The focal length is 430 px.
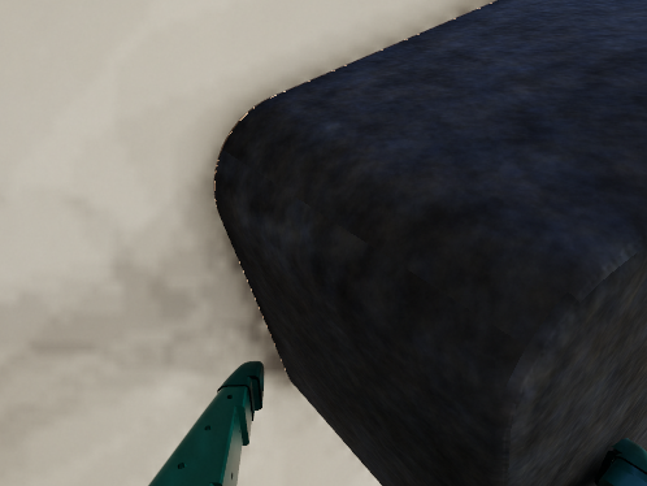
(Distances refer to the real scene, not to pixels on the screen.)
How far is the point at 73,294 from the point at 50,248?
0.01m

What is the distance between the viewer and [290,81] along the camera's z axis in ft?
0.41

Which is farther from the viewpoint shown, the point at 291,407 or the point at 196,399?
the point at 291,407

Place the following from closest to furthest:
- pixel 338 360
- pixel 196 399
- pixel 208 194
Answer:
pixel 338 360, pixel 208 194, pixel 196 399

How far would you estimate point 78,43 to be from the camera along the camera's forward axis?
93 millimetres

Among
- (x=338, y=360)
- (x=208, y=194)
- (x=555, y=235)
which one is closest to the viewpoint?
(x=555, y=235)

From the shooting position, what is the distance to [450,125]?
0.09 metres

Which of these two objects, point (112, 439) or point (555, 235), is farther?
point (112, 439)

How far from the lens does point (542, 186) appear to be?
0.07 metres

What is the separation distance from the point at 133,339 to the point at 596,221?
12.4cm

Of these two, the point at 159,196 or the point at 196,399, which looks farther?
the point at 196,399

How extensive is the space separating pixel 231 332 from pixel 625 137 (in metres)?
0.12

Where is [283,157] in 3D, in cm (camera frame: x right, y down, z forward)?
(-0.9, -2.0, 9.9)

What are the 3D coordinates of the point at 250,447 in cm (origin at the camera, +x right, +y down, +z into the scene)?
(-3.2, 8.7, 18.4)

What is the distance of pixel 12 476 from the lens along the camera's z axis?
0.422ft

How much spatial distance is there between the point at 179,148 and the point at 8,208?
1.69 inches

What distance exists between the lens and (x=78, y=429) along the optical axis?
0.13m

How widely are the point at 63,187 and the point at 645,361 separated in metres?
0.13

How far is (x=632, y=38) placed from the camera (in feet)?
0.35

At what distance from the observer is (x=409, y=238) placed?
7.1cm

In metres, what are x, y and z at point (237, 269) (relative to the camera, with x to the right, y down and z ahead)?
(-0.029, 0.009, 0.142)

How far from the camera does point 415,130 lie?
0.296 ft

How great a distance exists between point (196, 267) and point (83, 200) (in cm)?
3.8
